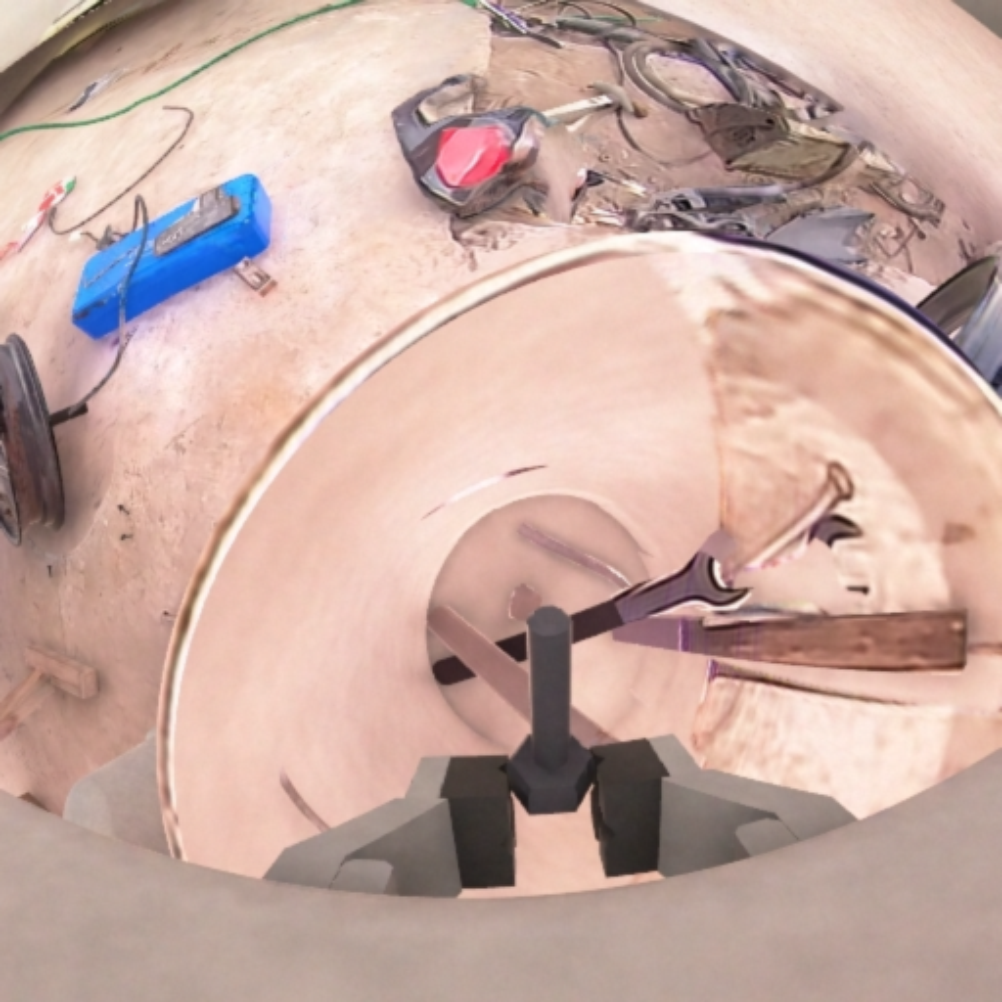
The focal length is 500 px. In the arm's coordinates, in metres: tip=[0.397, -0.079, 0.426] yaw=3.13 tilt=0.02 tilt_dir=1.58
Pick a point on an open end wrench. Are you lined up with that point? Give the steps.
Open end wrench: at (599, 619)
Spot straight below the gripper: (521, 568)
Gap right in the picture ~ 0.050 m
Gap up in the picture ~ -0.028 m
Picture right, in the arm's axes = (cos(yaw), sin(yaw)) = (cos(3.13), sin(3.13)) = (-1.000, 0.012)
Picture up, in the arm's axes = (-sin(yaw), cos(yaw)) = (-0.012, -1.000)
Move = gap right * picture right + gap up * picture up = 0.050 * (-1.000, 0.012) + (-0.028) * (-0.012, -1.000) = (-0.050, 0.029) m
New position = tip + move = (0.397, -0.079) + (-0.050, 0.029) = (0.347, -0.050) m
Length of the move = sqrt((-0.050)**2 + 0.029**2) = 0.058 m
Lined up (within 0.02 m)? 0.058 >= 0.02, so no
